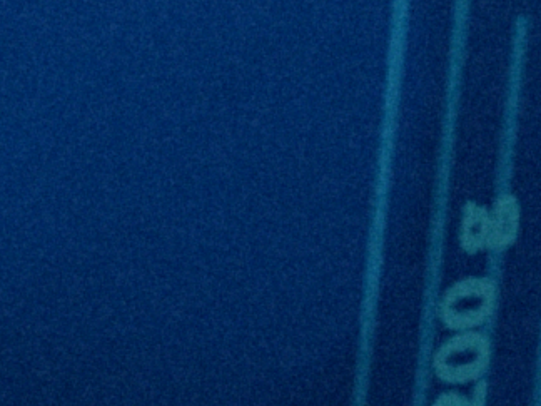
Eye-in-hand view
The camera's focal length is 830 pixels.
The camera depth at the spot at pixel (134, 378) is 91mm.
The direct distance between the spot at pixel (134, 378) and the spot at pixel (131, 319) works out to 7mm.
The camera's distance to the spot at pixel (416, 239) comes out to 93mm.
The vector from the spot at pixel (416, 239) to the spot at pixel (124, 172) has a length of 33mm.
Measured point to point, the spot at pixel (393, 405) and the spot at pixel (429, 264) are 16mm apart.
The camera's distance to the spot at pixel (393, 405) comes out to 94mm.
